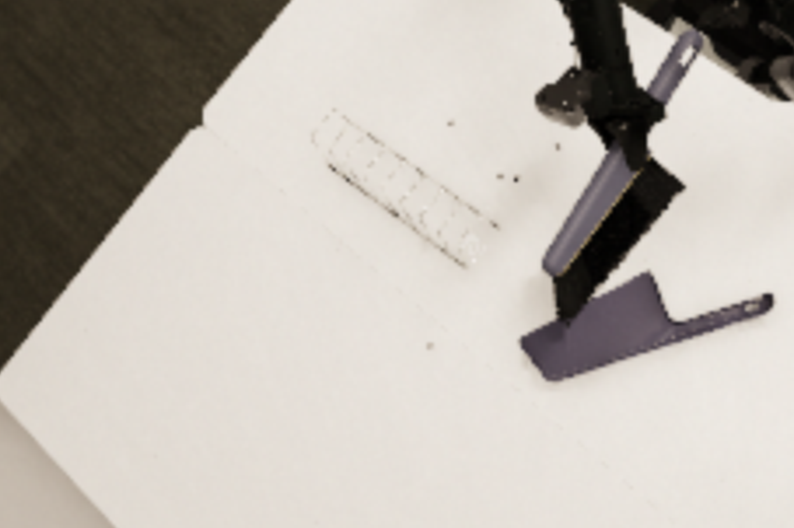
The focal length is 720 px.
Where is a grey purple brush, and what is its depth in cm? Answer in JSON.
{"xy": [610, 215], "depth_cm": 92.0}
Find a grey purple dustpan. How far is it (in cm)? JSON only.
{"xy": [638, 326], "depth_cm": 106.3}
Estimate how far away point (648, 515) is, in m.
1.028
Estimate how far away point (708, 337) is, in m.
1.045
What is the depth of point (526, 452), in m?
1.074
